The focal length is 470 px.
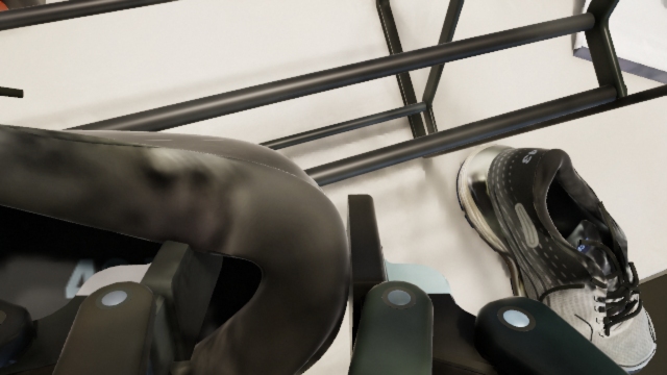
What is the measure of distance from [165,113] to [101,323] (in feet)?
0.424

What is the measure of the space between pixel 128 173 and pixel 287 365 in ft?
0.168

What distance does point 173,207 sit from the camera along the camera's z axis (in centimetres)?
9.9

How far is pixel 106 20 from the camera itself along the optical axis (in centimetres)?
41.6

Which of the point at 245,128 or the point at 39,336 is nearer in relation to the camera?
the point at 39,336

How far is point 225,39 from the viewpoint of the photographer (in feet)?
1.453

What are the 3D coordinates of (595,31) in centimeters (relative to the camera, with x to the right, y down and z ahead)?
(14.1, -8.4, 25.2)

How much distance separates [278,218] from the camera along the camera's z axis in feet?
0.302

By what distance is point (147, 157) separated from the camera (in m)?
0.098

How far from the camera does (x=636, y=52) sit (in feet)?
1.827

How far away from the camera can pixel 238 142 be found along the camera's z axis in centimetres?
12.0

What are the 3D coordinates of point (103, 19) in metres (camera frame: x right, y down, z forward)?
(-0.204, -0.150, 0.416)

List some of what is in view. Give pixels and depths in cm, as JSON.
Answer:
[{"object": "black wire rack", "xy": [598, 45], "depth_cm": 25.3}]

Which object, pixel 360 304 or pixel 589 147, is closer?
pixel 360 304

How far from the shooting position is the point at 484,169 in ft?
1.515

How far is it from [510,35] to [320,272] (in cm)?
19.7

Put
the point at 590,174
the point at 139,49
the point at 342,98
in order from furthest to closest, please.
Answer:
the point at 590,174
the point at 342,98
the point at 139,49

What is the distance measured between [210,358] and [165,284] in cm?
2.3
